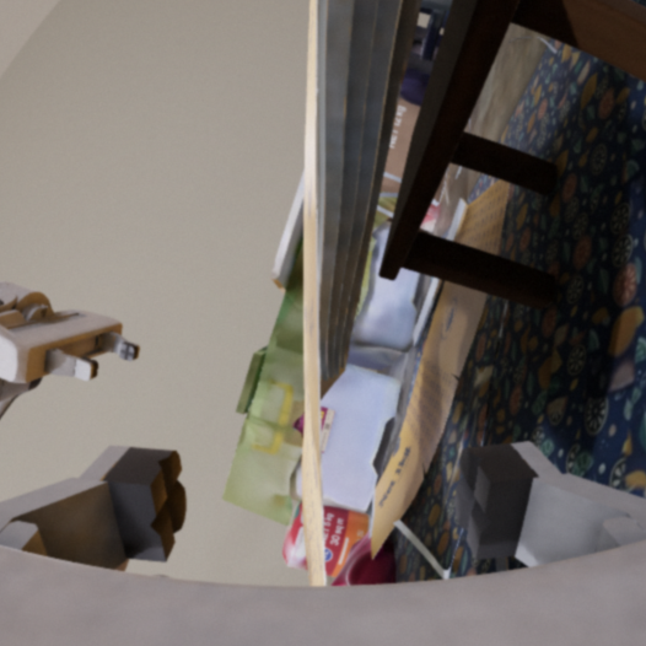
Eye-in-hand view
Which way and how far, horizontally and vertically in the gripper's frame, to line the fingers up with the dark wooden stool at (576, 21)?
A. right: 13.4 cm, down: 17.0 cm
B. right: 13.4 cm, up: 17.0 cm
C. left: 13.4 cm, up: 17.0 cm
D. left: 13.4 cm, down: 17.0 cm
B
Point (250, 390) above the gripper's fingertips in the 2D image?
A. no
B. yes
B
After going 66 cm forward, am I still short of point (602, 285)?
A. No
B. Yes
A
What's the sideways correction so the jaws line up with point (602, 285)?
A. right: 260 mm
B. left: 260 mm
A
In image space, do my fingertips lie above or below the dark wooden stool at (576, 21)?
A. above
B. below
B
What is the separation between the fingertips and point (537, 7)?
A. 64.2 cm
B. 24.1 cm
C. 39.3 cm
B
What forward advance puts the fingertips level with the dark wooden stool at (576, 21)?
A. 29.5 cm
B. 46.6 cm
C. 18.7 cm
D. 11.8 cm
D
